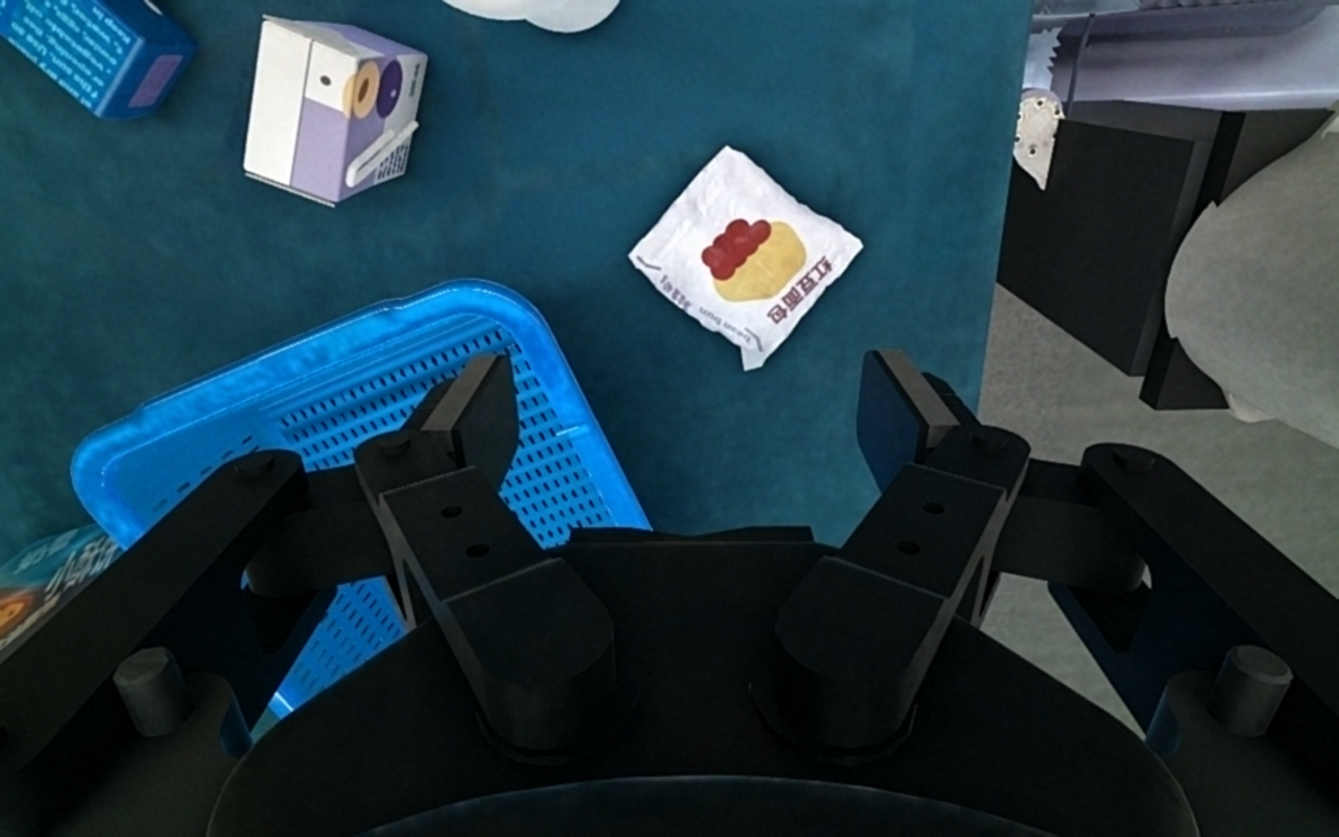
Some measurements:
Report the depth value at the white snack packet. Maybe 39.2 cm.
What distance is the small box at pixel (334, 135) from the camera at? 31.1 cm, roughly.
Am I right that the white snack packet is wider than 20 cm? True or false? False.
